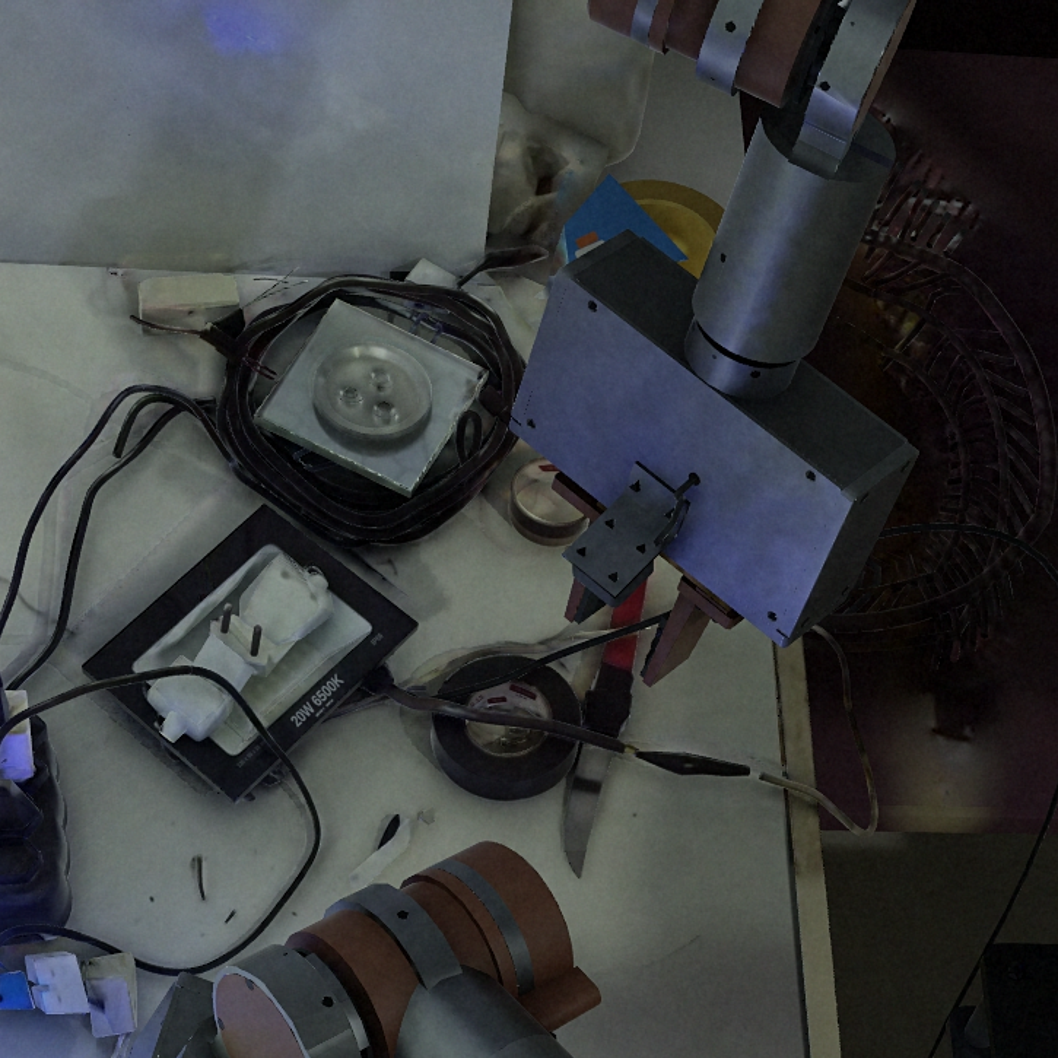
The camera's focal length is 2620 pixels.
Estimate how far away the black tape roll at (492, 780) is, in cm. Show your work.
Actual size: about 6.0 cm
Opposite edges: (433, 750), (565, 774)
Apparent size = sqrt((565 - 433)^2 + (774 - 750)^2) = 134 px
Distance from the camera = focal length * actual size / apparent size = 2620 * 6.0 / 134 = 117.3 cm
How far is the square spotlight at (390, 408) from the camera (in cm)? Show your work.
Actual size: about 8.6 cm
Opposite edges: (302, 346), (443, 445)
Apparent size = sqrt((443 - 302)^2 + (445 - 346)^2) = 172 px
Distance from the camera = focal length * actual size / apparent size = 2620 * 8.6 / 172 = 131.0 cm
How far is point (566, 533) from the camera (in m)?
1.24
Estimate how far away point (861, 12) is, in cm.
83.7
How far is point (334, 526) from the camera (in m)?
1.23
